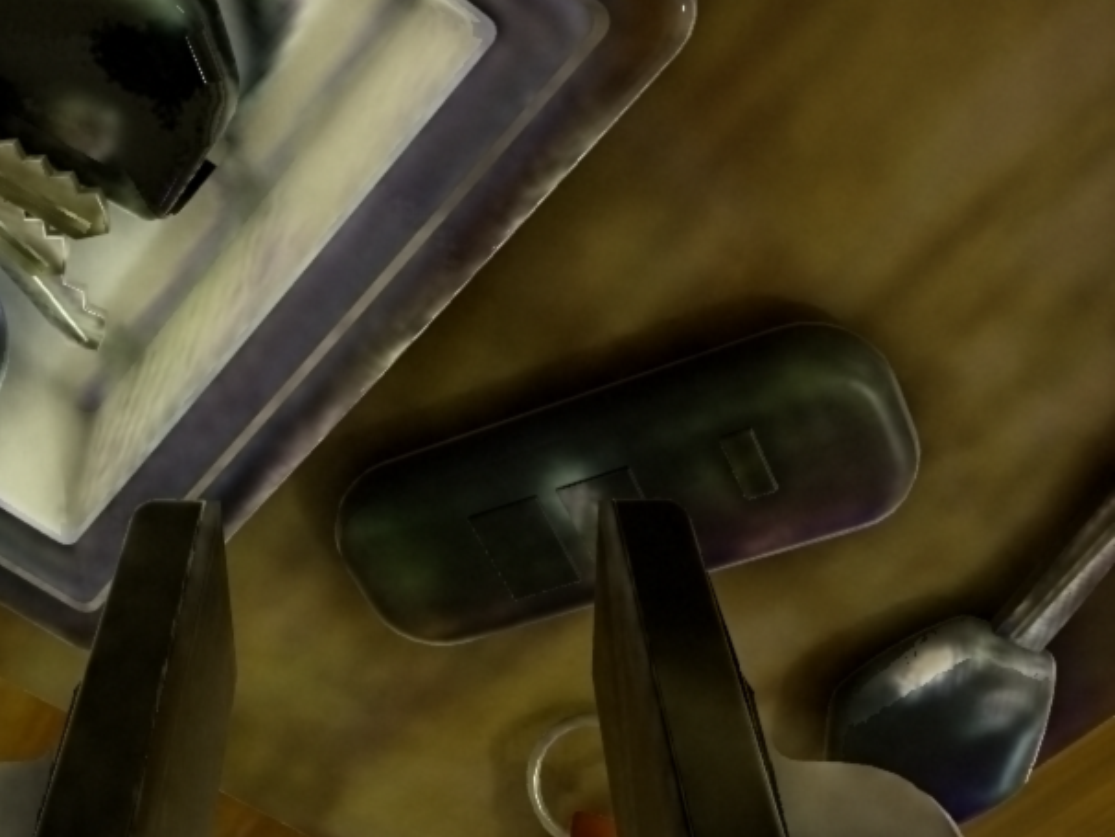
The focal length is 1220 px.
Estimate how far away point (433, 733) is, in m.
0.24
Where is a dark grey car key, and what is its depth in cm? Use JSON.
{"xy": [979, 740], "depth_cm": 20.7}
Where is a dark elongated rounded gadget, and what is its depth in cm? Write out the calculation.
Location: (841, 466)
Endpoints: (355, 582), (905, 399)
Size in pixels = sqrt((905 - 355)^2 + (582 - 399)^2) = 580 px
True size ≈ 9.1 cm
Distance = focal length * true size / size in pixels = 1220 * 9.1 / 580 = 19.1 cm
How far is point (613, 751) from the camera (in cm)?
10.0
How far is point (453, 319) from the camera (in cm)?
19.3
